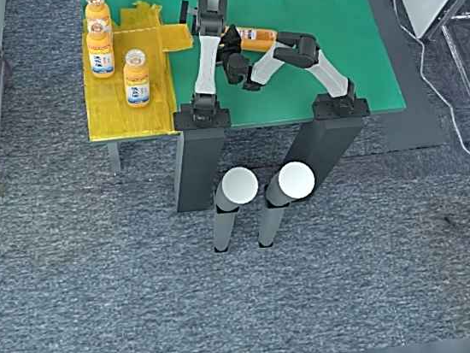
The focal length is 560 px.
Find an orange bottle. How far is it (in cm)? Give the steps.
Location: (135, 77)
Edge pixels: (124, 85), (149, 84)
Size in pixels = sqrt((149 - 124)^2 + (85 - 84)^2) = 25 px
Actual size: about 8.4 cm
Distance from the camera = focal length * actual size / size in pixels = 560 * 8.4 / 25 = 188.2 cm
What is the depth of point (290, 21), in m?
2.289
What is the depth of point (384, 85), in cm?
216.9
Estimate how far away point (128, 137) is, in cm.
200.1
